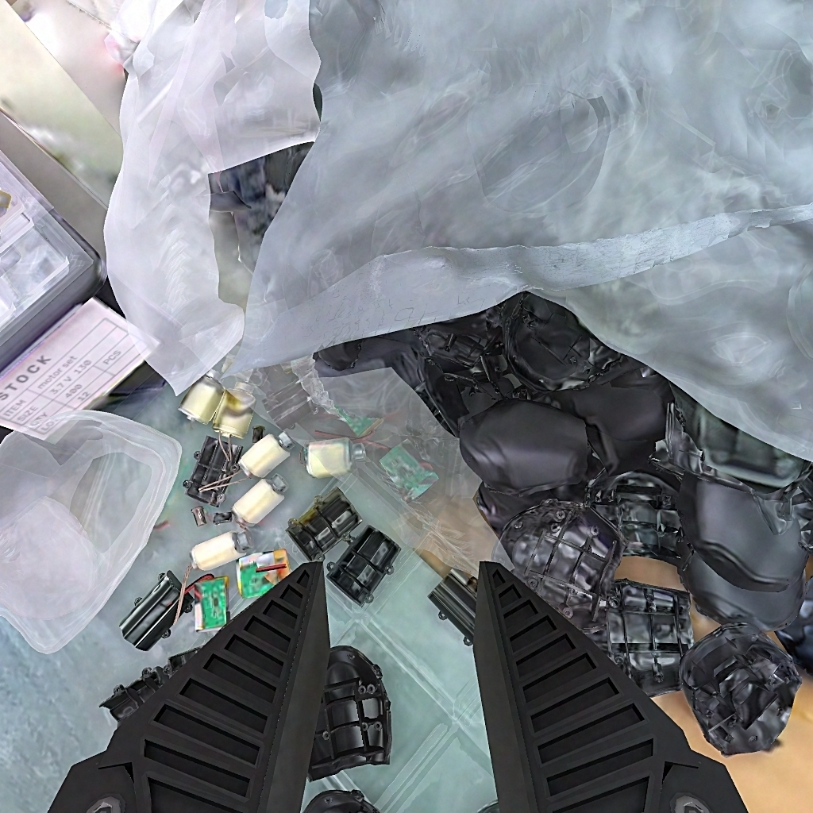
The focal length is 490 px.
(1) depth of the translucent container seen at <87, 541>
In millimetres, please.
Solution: 288
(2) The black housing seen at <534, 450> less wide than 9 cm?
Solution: yes
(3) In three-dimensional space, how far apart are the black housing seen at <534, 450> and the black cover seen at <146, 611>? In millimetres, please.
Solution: 237
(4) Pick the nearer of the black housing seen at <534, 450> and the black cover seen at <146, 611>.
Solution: black housing
